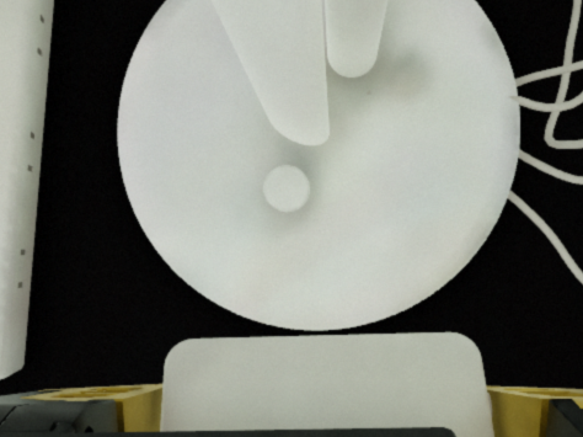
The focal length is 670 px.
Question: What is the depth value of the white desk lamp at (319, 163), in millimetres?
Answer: 250 millimetres

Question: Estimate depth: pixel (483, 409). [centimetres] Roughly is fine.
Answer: 13 centimetres

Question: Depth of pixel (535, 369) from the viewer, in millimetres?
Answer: 256 millimetres

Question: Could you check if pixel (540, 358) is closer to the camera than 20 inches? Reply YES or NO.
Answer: YES

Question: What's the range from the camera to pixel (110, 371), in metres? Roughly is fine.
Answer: 0.27 metres

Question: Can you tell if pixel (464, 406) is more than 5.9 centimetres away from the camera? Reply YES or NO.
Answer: YES

